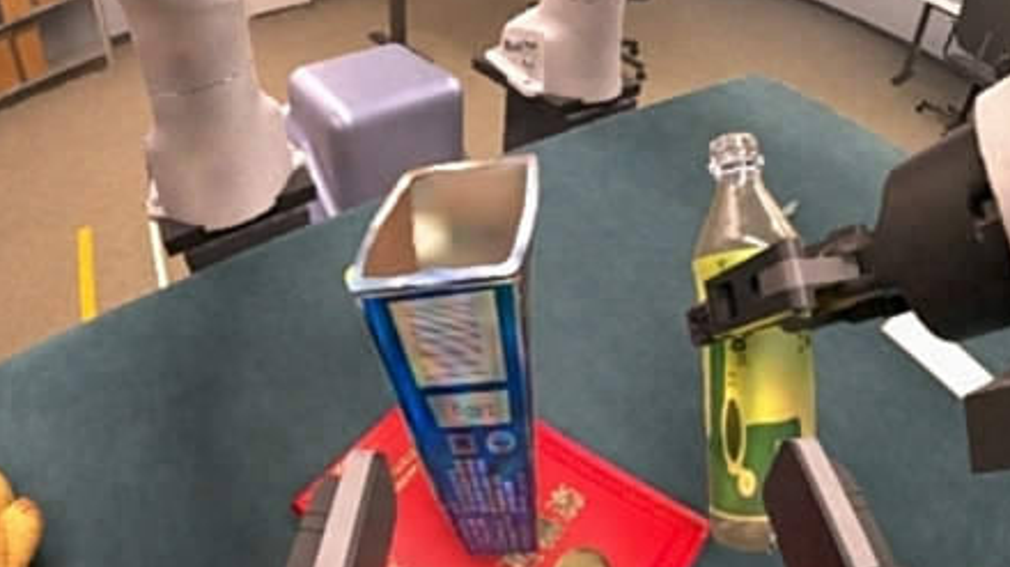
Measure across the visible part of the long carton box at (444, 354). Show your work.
Physical span ≈ 4.5 cm
Endpoints: (377, 354), (532, 354)
Apparent span = 532 − 377 = 155 px
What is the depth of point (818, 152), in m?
0.720
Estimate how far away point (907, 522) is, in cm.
30.4
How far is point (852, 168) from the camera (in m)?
0.697
